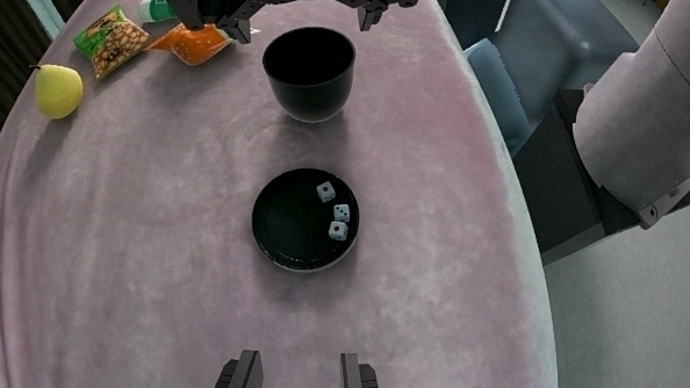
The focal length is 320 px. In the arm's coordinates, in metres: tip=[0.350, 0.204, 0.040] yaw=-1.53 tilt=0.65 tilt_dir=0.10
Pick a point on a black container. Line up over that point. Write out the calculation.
Black container: at (303, 239)
Spot straight below the gripper: (317, 355)
Offset right in the picture ~ -0.010 m
Offset up in the picture ~ 0.088 m
Picture right, in the arm's axes = (cos(yaw), sin(yaw)) = (cos(-1.53), sin(-1.53)) = (0.041, -0.999)
Picture up, in the arm's axes = (-sin(yaw), cos(yaw)) = (0.999, 0.041)
Move = offset right * picture right + offset up * picture up = -0.010 * (0.041, -0.999) + 0.088 * (0.999, 0.041) = (0.088, 0.014) m
Goal = tip + move = (0.350, 0.204) + (0.088, 0.014) = (0.438, 0.218) m
Distance to move = sqrt(0.088**2 + 0.014**2) = 0.089 m
Lined up already (within 0.02 m)? 0.089 >= 0.02, so no
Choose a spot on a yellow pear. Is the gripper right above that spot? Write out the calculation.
Yellow pear: at (50, 79)
Spot straight below the gripper: (317, 355)
Offset right in the picture ~ -0.337 m
Offset up in the picture ~ 0.250 m
Picture right, in the arm's axes = (cos(yaw), sin(yaw)) = (cos(-1.53), sin(-1.53)) = (0.041, -0.999)
Picture up, in the arm's axes = (-sin(yaw), cos(yaw)) = (0.999, 0.041)
Move = offset right * picture right + offset up * picture up = -0.337 * (0.041, -0.999) + 0.250 * (0.999, 0.041) = (0.236, 0.347) m
Goal = tip + move = (0.350, 0.204) + (0.236, 0.347) = (0.586, 0.551) m
Distance to move = sqrt(0.236**2 + 0.347**2) = 0.420 m
Lined up (within 0.02 m)? 0.420 >= 0.02, so no
